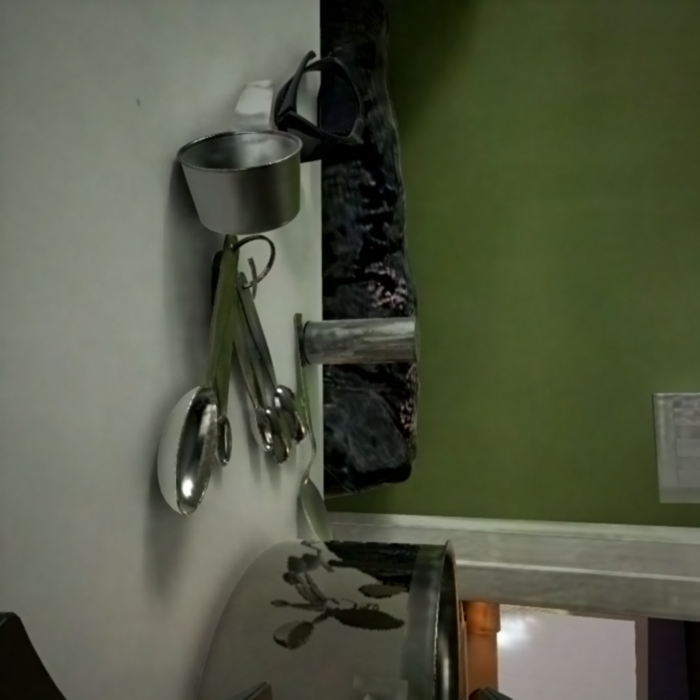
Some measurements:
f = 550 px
Exercise: find the lateral displacement from the fingertips to point (191, 51). (Unit: centimeters) Tell me briefly.
From here, 8.7 centimetres left.
State the gripper-frame displacement from the fingertips to the silver cylindrical container near (370, 338). (Unit: centimeters) Tell me briefly.
0.3 centimetres left, 1.6 centimetres up and 25.6 centimetres forward.
Along the direction of approach, how far does the silver utensil near (310, 489) lie ahead of the tips, in centimeters? Tell me briefly.
Something like 23.2 centimetres.
Please tell me how far I should go up or down in the gripper's own frame to center on the sunglasses near (332, 115). (Unit: centimeters) Tell me briefly.
Looks like 16.7 centimetres up.
